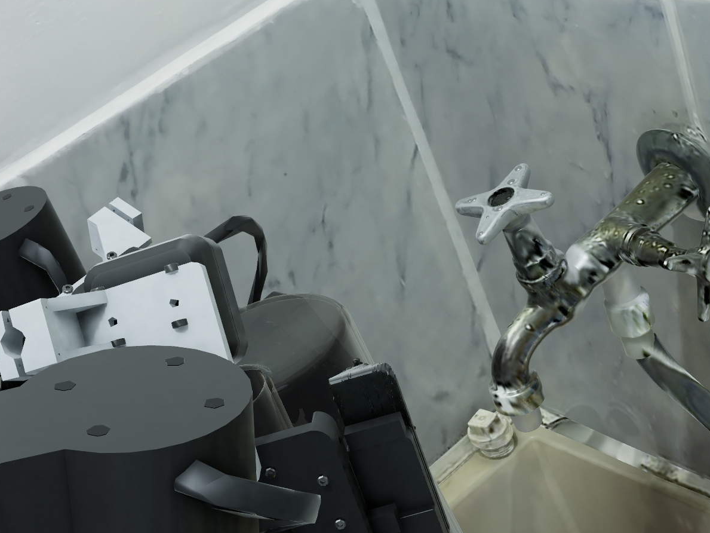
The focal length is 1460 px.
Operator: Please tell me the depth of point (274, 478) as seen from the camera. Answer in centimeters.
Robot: 44.7 cm.
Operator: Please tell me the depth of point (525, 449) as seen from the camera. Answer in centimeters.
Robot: 102.4 cm.
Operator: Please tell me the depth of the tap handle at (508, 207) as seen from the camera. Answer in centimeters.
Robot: 67.1 cm.
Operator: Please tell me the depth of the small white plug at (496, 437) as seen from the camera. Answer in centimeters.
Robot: 100.9 cm.
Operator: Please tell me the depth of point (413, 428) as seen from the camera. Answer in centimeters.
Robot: 47.0 cm.
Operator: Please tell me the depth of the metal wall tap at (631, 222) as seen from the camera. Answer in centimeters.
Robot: 70.9 cm.
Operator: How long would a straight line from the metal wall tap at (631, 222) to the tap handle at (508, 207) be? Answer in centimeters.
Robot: 7.5 cm.
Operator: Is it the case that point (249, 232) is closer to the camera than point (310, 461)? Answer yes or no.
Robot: No.
